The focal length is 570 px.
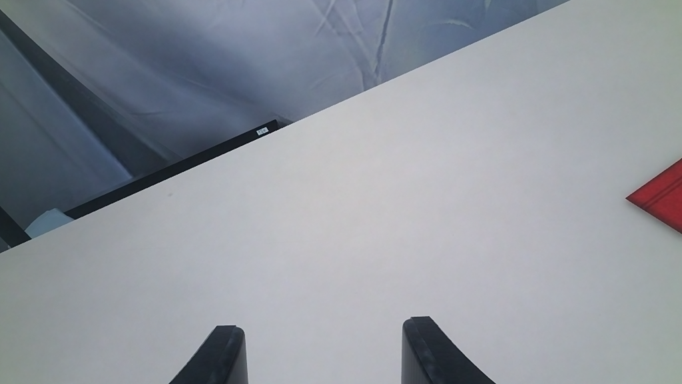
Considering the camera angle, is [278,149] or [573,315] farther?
[278,149]

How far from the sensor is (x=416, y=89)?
648mm

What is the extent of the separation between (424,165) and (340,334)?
0.629ft

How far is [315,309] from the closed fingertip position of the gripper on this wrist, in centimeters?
36.2

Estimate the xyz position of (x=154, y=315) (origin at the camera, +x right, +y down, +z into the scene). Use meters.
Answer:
(-0.178, 0.118, 0.541)

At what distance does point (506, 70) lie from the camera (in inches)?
24.20

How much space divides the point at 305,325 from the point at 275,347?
0.098 feet

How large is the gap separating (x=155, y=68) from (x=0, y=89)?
25.3cm

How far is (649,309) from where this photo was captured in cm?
38.2

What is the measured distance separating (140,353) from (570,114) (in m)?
0.456

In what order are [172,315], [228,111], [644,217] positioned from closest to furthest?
[644,217] < [172,315] < [228,111]

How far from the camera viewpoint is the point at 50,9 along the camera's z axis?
786 mm

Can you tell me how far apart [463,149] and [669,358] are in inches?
10.21

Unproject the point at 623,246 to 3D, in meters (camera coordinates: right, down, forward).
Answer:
(0.210, 0.040, 0.421)

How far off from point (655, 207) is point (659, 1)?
0.297m

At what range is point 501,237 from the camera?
0.464 metres

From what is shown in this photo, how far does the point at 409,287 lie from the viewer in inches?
18.18

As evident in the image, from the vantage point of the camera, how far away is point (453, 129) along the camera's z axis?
0.578 metres

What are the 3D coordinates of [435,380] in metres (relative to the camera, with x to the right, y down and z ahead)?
(0.016, 0.031, 0.095)

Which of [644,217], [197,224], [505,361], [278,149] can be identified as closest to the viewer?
[505,361]

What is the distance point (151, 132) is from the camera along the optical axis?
38.60 inches

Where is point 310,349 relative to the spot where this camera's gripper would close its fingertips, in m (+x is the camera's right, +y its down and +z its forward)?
(-0.021, 0.089, 0.330)

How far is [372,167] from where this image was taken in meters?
0.580

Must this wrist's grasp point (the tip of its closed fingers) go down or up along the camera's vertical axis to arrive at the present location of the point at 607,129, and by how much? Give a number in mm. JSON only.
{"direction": "up", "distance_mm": 93}

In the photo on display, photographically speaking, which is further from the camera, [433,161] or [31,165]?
[31,165]

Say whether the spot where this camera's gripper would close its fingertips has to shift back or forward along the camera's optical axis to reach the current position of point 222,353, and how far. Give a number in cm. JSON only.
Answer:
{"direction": "back", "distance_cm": 1.8}
